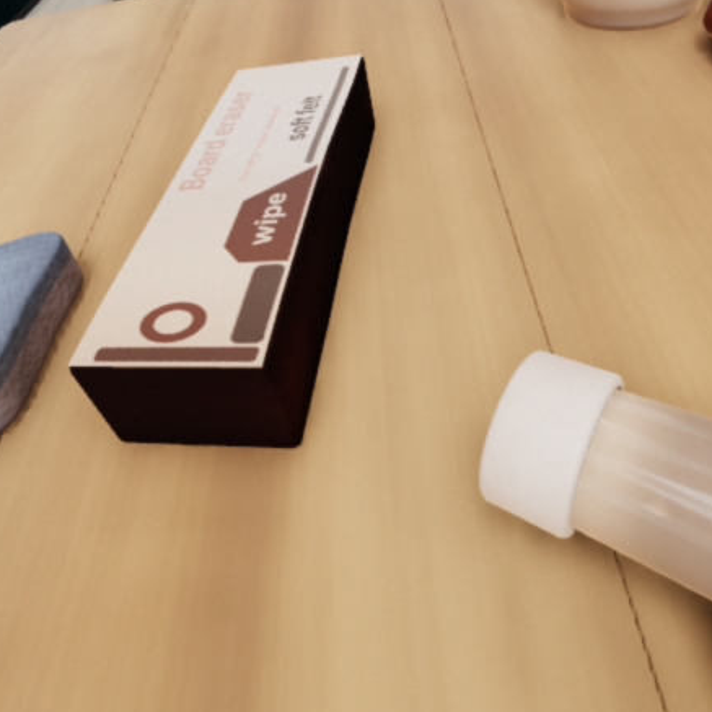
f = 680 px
* **sensor-to-spot at (339, 414) distance:** 7.0 in
* **the spot at (339, 424) camera depth:** 6.9 in
* **the spot at (292, 4) vs the spot at (641, 693) nearer:** The spot at (641, 693)
* **the spot at (230, 611) camera depth:** 5.9 in
* **point-to-point distance the spot at (641, 693)–the spot at (230, 611):** 3.1 in
